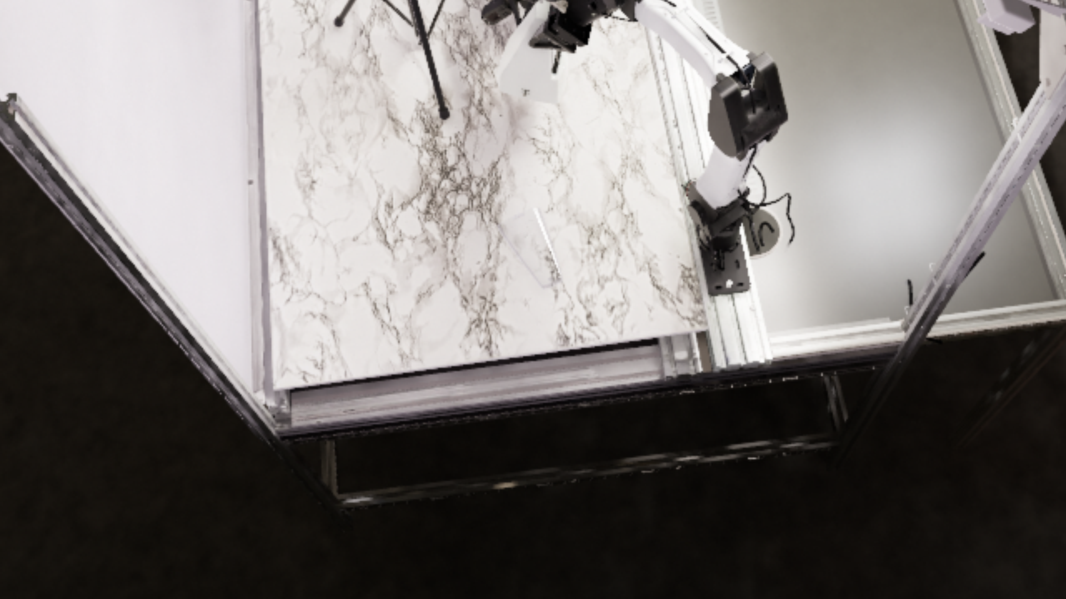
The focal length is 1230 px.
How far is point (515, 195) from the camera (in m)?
2.101
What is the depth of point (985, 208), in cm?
151.6
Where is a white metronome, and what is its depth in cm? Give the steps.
Position in the image: (527, 82)
Edge pixels: (508, 42), (567, 57)
Span in the image = √((567 − 508)² + (57 − 42)²) = 61 px
True span ≈ 10.0 cm
Depth = focal length × true span / span in the image = 1230 × 10.0 / 61 = 201.6 cm
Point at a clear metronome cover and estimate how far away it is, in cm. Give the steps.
Position in the image: (522, 240)
Edge pixels: (516, 214), (552, 286)
Span in the image = √((552 − 516)² + (286 − 214)²) = 80 px
True span ≈ 14.1 cm
Depth = focal length × true span / span in the image = 1230 × 14.1 / 80 = 216.8 cm
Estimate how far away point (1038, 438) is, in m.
2.583
